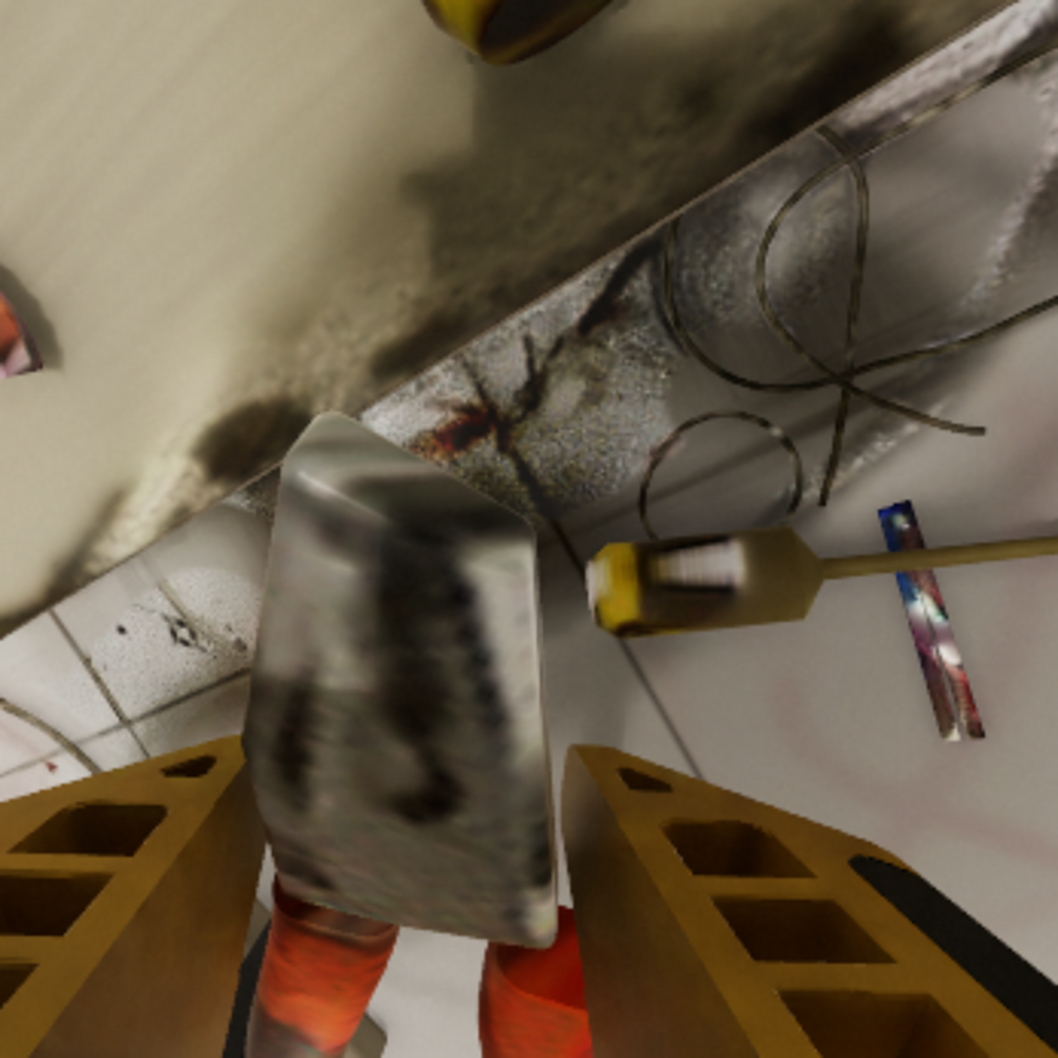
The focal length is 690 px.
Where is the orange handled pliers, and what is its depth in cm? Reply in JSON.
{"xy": [379, 727], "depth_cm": 7.3}
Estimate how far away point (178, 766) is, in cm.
8.2
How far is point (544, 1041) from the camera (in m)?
0.100
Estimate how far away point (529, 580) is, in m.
0.061
